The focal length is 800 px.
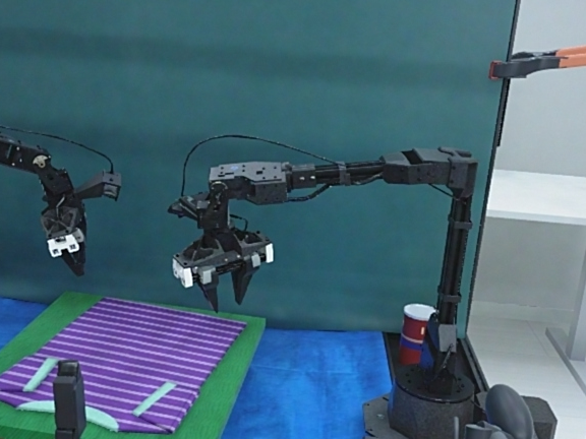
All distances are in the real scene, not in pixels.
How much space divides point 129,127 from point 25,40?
259 millimetres

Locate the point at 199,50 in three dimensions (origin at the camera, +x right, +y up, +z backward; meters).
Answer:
(-0.178, 0.324, -1.534)

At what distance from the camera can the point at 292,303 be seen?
1659 millimetres

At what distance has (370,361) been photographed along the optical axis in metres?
1.532

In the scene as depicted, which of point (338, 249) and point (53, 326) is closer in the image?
point (53, 326)

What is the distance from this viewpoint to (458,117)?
1555 mm

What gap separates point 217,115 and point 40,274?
19.88 inches

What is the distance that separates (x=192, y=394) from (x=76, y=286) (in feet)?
1.889

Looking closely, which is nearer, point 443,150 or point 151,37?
point 443,150

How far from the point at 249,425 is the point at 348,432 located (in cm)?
15.9

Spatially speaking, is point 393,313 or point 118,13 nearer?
point 118,13

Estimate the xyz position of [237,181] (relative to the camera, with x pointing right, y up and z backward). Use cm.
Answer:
(-8.0, 5.5, -115.1)

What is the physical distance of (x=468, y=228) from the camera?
3.869ft

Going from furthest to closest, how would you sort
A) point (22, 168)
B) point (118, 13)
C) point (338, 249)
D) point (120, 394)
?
point (338, 249) → point (118, 13) → point (22, 168) → point (120, 394)

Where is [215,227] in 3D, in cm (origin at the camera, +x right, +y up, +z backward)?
(-11.5, -1.1, -118.0)

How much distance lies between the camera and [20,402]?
112.5 centimetres

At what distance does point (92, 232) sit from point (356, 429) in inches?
27.16

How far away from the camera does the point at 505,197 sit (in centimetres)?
302.2

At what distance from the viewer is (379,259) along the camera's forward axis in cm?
163.7

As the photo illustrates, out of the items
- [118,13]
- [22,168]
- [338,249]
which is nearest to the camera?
[22,168]

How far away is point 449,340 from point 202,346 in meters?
0.413

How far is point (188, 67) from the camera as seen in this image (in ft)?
5.065

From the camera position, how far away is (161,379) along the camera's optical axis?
1229mm
